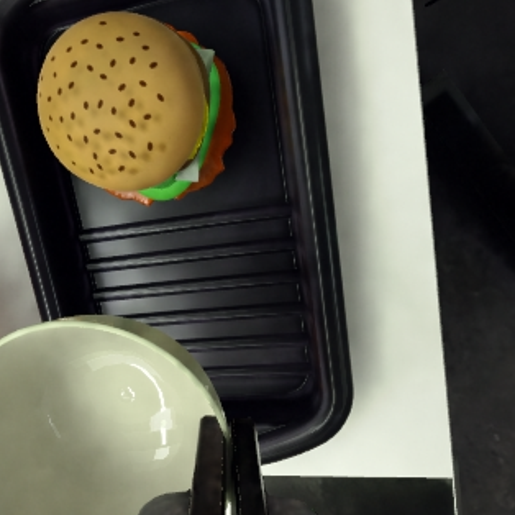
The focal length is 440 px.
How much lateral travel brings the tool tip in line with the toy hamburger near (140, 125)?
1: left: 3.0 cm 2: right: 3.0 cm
1
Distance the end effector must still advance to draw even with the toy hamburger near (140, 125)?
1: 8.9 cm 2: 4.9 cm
2
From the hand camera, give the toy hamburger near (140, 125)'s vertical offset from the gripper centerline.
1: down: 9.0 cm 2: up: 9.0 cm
2
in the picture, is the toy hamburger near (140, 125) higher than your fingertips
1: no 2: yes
2
